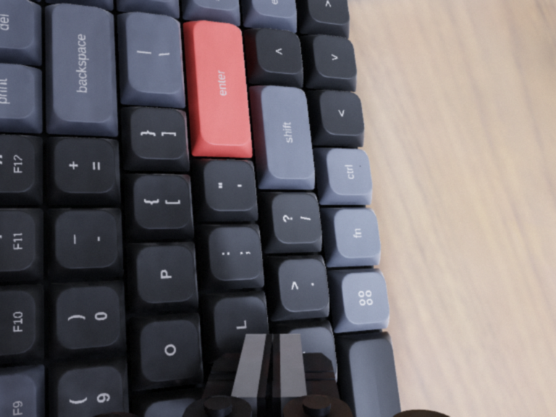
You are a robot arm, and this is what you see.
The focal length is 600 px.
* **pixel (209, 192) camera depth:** 16 cm.
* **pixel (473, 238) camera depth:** 22 cm.
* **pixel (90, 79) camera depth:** 16 cm.
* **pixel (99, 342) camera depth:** 14 cm.
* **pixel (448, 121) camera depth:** 23 cm.
